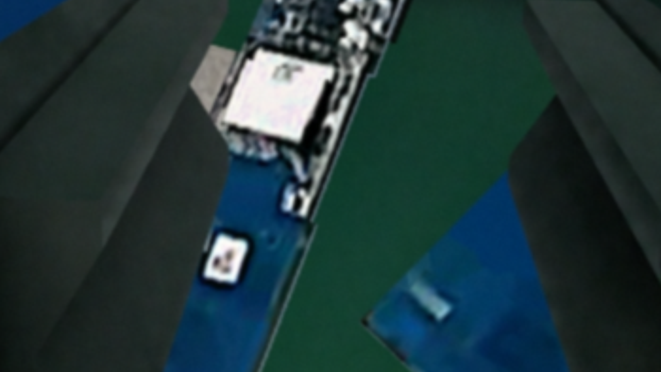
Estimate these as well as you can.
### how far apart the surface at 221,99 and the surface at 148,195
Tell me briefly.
Roughly 8.4 cm.

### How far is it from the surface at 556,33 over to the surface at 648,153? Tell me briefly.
Roughly 3.1 cm.

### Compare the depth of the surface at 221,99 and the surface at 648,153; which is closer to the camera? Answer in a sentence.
It looks like the surface at 648,153 is nearer.

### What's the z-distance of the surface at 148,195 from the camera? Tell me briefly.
8.8 cm or so.

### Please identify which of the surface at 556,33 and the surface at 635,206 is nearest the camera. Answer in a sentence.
The surface at 635,206 is nearer.

